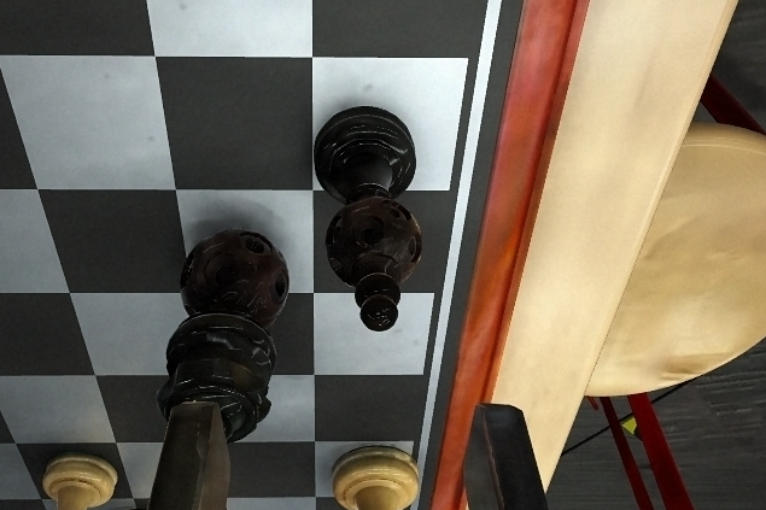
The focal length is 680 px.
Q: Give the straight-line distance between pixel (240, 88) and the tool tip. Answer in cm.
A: 9.9 centimeters, roughly.
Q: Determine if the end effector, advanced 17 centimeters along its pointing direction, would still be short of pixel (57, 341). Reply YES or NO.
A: NO.
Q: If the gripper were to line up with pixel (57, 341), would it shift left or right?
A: Left, I think.
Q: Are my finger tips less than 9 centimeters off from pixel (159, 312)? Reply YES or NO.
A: NO.
